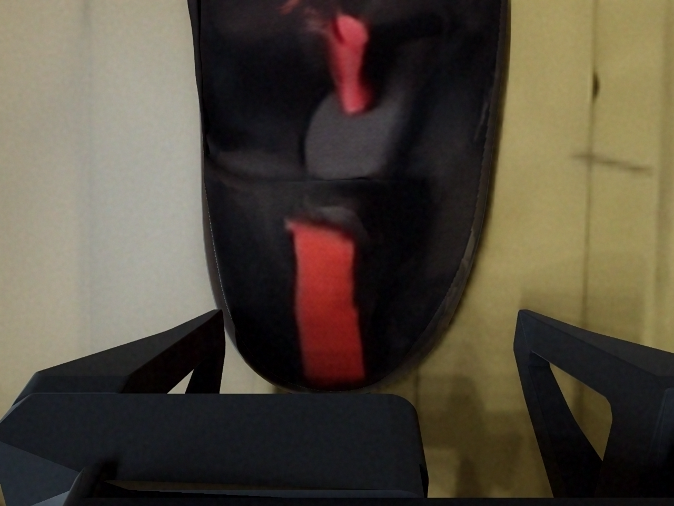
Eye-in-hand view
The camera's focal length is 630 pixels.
Which one's nearer, the surface at column 177, row 275 or the surface at column 345, row 132?
Options: the surface at column 345, row 132 | the surface at column 177, row 275
=> the surface at column 345, row 132
Which one is deeper in the image, the surface at column 463, row 62 or the surface at column 79, row 128?
Options: the surface at column 79, row 128 | the surface at column 463, row 62
=> the surface at column 79, row 128
How far away does the surface at column 528, row 166 sit from the point where this was shot?
Options: 466mm | 932mm | 233mm
=> 233mm
Estimate the camera's range to the surface at column 76, row 184.
Options: 145mm | 374mm | 233mm
=> 233mm
